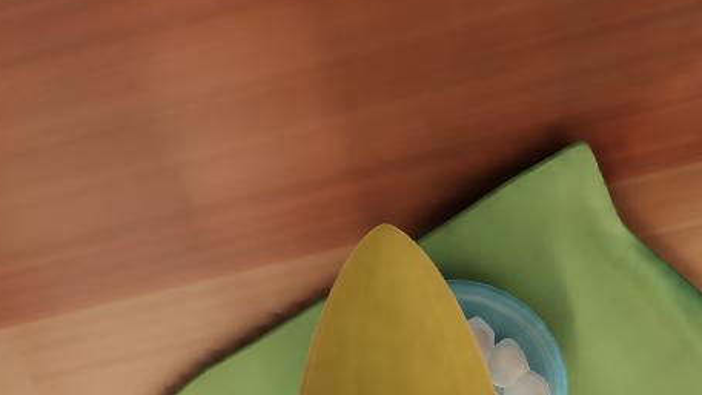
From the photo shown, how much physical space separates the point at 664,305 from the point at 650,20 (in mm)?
51

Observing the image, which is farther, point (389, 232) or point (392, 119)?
point (392, 119)

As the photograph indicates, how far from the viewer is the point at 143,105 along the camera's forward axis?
17.3 cm

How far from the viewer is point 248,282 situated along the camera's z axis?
0.604ft

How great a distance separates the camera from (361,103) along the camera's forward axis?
172mm

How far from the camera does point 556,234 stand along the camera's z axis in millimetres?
175

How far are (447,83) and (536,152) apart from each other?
0.020 meters

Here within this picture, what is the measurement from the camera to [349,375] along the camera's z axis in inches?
4.41

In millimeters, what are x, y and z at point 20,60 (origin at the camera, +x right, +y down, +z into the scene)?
(-56, -23, 170)

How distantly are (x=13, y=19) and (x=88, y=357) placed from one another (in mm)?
65

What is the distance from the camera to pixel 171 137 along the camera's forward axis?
17.5cm

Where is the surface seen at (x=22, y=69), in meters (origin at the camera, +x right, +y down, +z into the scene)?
(-0.056, -0.022, 0.171)

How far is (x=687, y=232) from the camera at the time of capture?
7.08 inches

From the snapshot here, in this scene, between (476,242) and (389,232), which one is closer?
(389,232)

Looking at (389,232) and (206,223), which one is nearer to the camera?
(389,232)

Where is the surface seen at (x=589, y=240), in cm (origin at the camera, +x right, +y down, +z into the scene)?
(4.2, 0.8, 17.5)

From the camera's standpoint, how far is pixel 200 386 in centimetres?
18.7

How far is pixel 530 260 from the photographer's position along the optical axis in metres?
0.177

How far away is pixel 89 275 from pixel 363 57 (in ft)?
0.214

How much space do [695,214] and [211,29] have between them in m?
0.092
